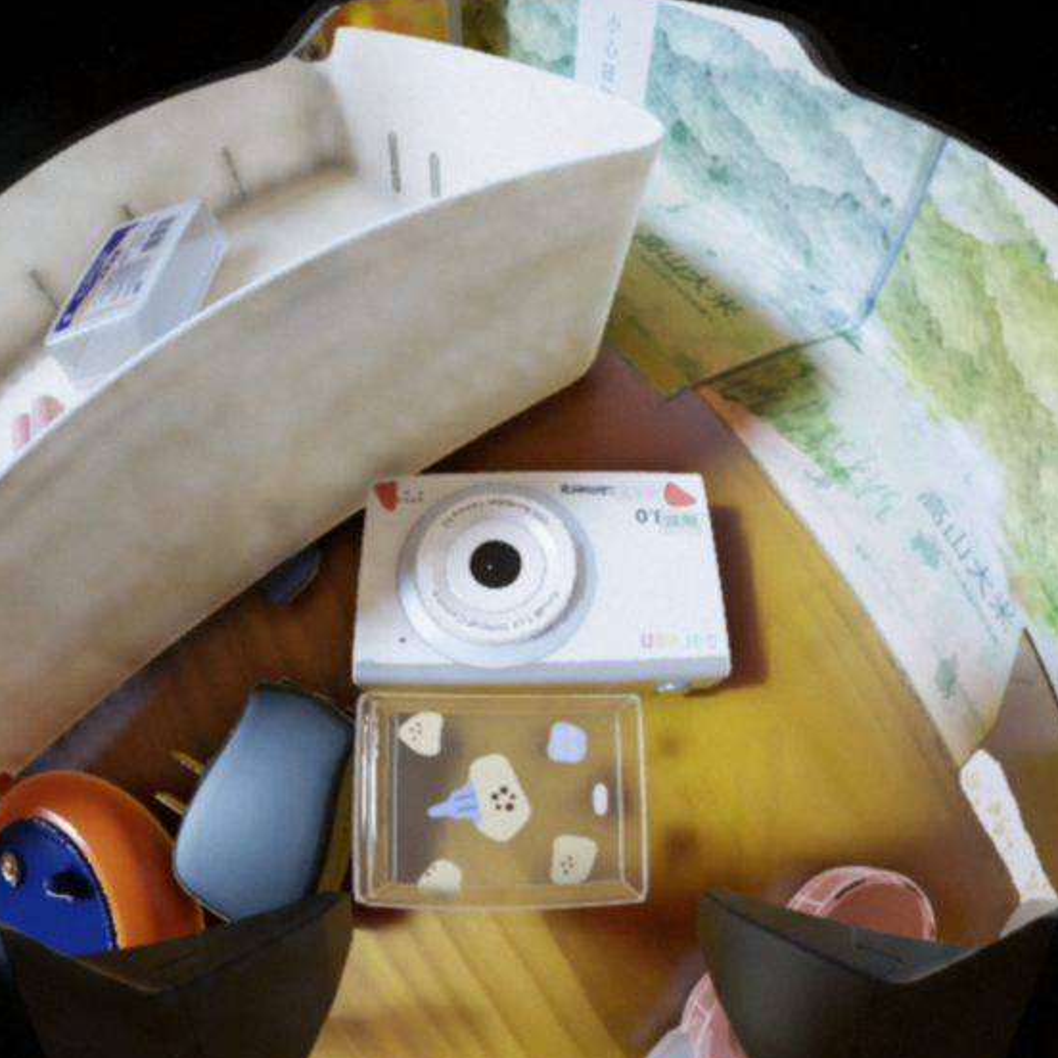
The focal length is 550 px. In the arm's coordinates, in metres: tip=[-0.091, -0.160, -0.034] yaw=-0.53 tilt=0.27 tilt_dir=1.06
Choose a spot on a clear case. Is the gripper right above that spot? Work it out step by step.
Clear case: pixel (430, 834)
Spot straight below the gripper: (523, 889)
Error right in the image ≈ -0.019 m
Error up in the image ≈ 0.017 m
Image right, in the arm's axes = (cos(yaw), sin(yaw)) = (cos(-0.53), sin(-0.53)) = (0.863, -0.506)
Image up, in the arm's axes = (-sin(yaw), cos(yaw)) = (0.506, 0.863)
Move = error right * image right + error up * image up = -0.019 * (0.863, -0.506) + 0.017 * (0.506, 0.863) = (-0.008, 0.024) m
Goal = tip + move = (-0.091, -0.160) + (-0.008, 0.024) = (-0.099, -0.136) m
Distance to move = sqrt((-0.008)^2 + 0.024^2) = 0.025 m
Lined up (within 0.02 m)? 0.025 >= 0.02, so no
